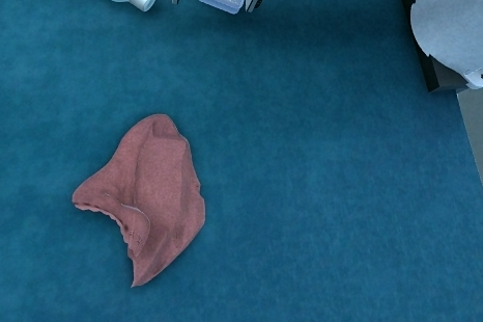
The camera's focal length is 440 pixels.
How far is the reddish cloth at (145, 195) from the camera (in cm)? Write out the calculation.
Actual span ~ 13.5 cm
Edges: (114, 153), (184, 248)
Span in pixels = sqrt((184 - 114)**2 + (248 - 153)**2) = 118 px
Distance = focal length * actual span / span in pixels = 440 * 13.5 / 118 = 50.3 cm
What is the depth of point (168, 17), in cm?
57.6
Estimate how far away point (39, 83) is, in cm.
52.8
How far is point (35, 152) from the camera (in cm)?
50.9
